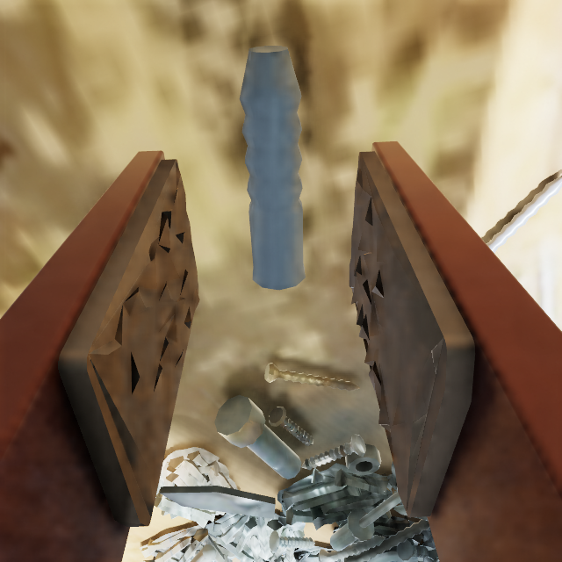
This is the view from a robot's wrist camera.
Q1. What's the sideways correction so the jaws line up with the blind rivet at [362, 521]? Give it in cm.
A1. right by 2.5 centimetres

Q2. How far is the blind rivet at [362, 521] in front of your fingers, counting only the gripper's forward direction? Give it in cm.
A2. 1.0 centimetres

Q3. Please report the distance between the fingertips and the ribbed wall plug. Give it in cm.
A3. 1.6 centimetres

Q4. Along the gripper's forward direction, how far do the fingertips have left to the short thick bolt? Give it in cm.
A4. 1.0 centimetres

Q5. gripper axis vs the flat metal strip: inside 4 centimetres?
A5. no

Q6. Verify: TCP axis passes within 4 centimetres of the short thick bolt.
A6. no

